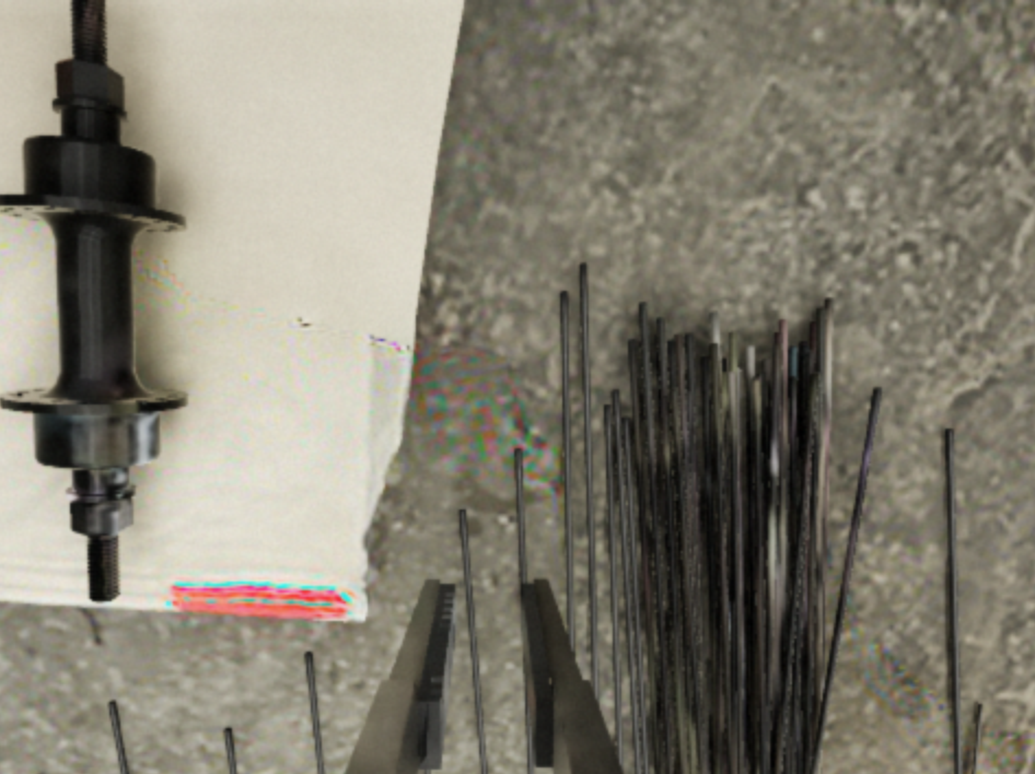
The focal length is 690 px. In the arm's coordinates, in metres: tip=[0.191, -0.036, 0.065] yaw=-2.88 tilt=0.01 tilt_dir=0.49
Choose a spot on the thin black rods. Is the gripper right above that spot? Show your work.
Thin black rods: pixel (797, 560)
Going straight down, the gripper lands at: (488, 547)
Offset right in the image ≈ 0.088 m
Offset up in the image ≈ 0.000 m
Image right, in the arm's axes = (cos(yaw), sin(yaw)) = (cos(-2.88), sin(-2.88)) = (-0.966, -0.259)
Image up, in the arm's axes = (-sin(yaw), cos(yaw)) = (0.259, -0.966)
Move = offset right × image right + offset up × image up = 0.088 × (-0.966, -0.259) + 0.000 × (0.259, -0.966) = (-0.085, -0.023) m
New position = tip + move = (0.191, -0.036) + (-0.085, -0.023) = (0.106, -0.059) m
Distance to move = √((-0.085)² + (-0.023)²) = 0.088 m
Lined up (within 0.02 m)? 0.088 ≥ 0.02, so no
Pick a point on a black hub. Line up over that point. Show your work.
Black hub: pixel (103, 176)
Going straight down, the gripper lands at: (488, 547)
Offset right in the image ≈ -0.088 m
Offset up in the image ≈ 0.100 m
Image right, in the arm's axes = (cos(yaw), sin(yaw)) = (cos(-2.88), sin(-2.88)) = (-0.966, -0.259)
Image up, in the arm's axes = (-sin(yaw), cos(yaw)) = (0.259, -0.966)
Move = offset right × image right + offset up × image up = -0.088 × (-0.966, -0.259) + 0.100 × (0.259, -0.966) = (0.111, -0.074) m
New position = tip + move = (0.191, -0.036) + (0.111, -0.074) = (0.302, -0.110) m
Distance to move = √(0.111² + (-0.074)²) = 0.133 m
Lined up before moving (within 0.02 m)? 0.133 ≥ 0.02, so no
